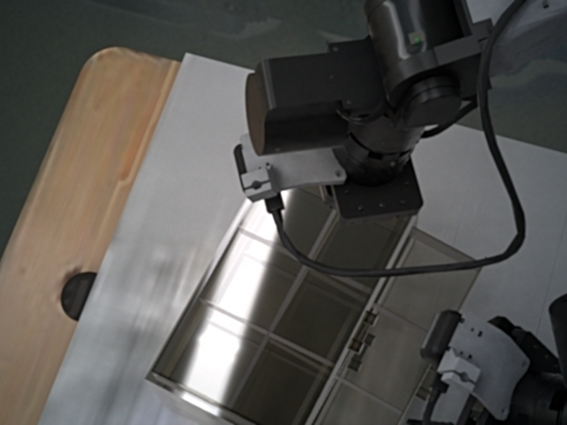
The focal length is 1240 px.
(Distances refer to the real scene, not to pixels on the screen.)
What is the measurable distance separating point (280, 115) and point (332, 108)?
3.5 centimetres

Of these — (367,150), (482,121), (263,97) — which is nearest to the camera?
(482,121)

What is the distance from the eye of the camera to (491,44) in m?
0.74

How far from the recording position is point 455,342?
0.91m

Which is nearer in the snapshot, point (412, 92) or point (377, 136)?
point (412, 92)

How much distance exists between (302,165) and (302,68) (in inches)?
4.66

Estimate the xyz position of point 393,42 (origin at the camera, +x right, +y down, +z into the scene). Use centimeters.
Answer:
(6.8, -10.5, 76.4)

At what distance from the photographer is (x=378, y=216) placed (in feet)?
2.99

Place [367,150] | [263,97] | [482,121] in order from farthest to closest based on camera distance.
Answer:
[367,150], [263,97], [482,121]

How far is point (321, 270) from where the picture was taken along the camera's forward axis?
88.7 cm

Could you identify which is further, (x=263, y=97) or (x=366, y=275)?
(x=366, y=275)

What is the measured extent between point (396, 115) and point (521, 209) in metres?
0.10

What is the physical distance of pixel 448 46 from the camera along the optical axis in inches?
29.47

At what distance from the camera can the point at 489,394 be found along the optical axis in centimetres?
91.3

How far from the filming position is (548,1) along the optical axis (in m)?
0.74

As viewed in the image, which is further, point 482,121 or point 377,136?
point 377,136

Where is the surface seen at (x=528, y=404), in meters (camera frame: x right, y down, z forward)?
(0.182, 0.142, 0.916)

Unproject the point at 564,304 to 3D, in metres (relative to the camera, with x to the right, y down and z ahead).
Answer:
(0.198, 0.065, 0.873)

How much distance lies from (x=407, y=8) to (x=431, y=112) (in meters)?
0.07

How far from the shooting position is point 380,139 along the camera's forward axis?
848 millimetres

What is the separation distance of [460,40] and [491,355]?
27.5 cm

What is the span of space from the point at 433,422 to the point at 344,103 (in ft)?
0.99

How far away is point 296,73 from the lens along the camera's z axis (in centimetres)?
80.0
